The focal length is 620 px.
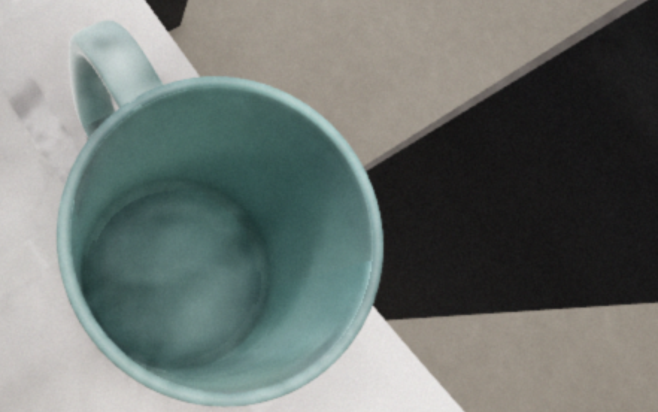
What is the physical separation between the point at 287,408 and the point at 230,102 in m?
0.13

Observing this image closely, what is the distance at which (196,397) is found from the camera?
129mm

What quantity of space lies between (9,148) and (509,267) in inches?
13.16

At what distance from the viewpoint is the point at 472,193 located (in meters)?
0.43

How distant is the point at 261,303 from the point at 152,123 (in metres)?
0.10

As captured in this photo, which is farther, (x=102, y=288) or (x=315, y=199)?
(x=102, y=288)

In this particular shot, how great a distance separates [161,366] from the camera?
21.2 centimetres

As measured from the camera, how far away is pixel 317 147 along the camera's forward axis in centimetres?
16.2

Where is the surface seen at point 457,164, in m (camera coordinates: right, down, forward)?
(0.082, -0.027, 0.422)

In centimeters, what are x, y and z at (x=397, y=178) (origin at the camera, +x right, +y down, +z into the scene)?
(5.1, -2.1, 48.5)

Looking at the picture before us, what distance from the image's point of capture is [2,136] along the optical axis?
21.6cm

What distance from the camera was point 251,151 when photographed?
0.18 m

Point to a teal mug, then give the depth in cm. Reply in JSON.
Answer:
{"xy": [242, 238], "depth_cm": 23.8}

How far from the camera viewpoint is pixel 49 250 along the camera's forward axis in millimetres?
214

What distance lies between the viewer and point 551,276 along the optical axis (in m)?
0.41

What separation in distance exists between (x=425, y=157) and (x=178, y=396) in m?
0.34

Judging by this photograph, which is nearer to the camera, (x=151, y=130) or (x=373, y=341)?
(x=151, y=130)

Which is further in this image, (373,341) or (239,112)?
(373,341)
